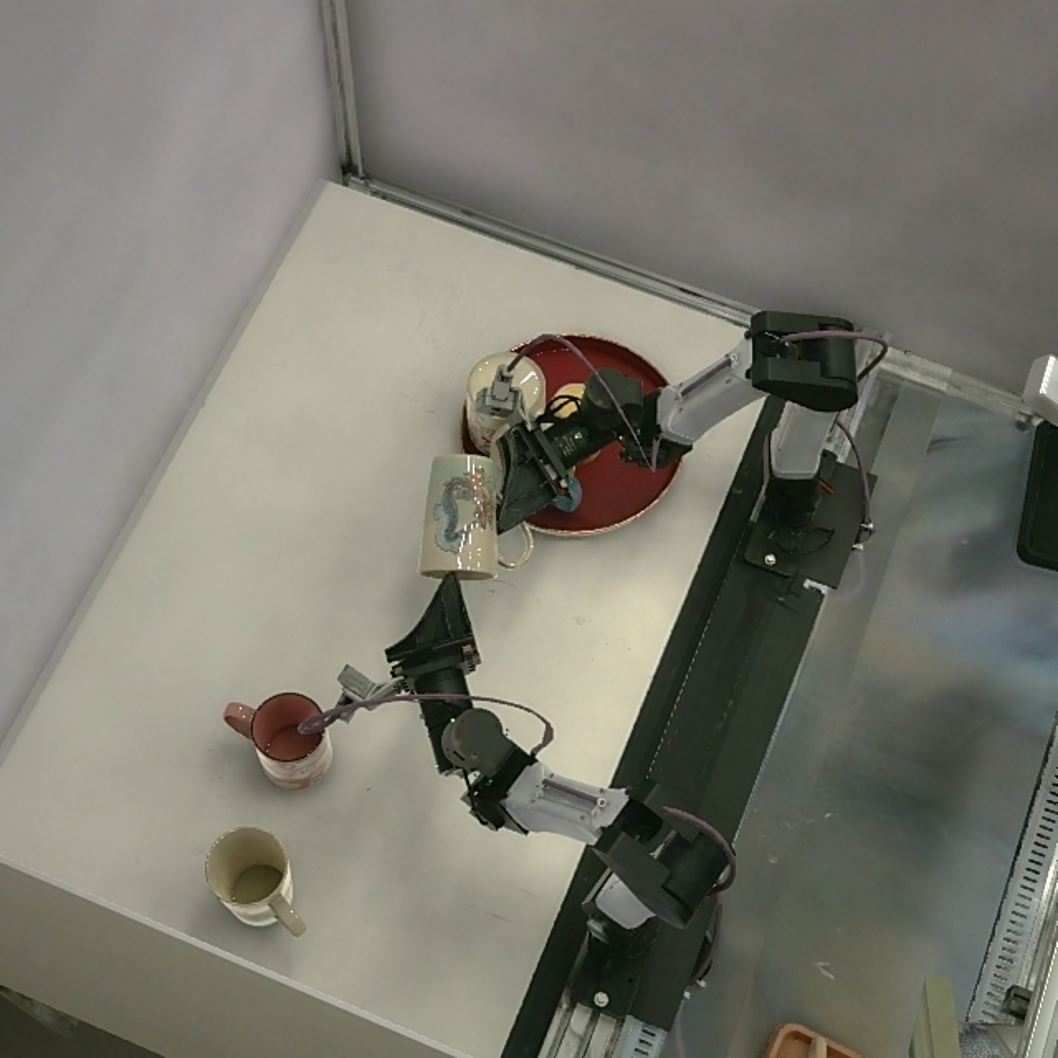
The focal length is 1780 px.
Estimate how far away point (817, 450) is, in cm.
217.1
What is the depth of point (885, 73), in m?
2.05
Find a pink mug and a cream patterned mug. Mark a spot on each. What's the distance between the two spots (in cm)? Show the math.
Pink mug: at (280, 746), depth ≈ 220.2 cm
Cream patterned mug: at (457, 496), depth ≈ 207.7 cm
Offset in the image plane ≈ 38.0 cm
Depth offset = 220.2 - 207.7 = 12.5 cm
Total distance = √(offset in the image plane² + depth offset²) = √(38.0² + 12.5²) = 40.0 cm
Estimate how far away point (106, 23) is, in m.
1.80
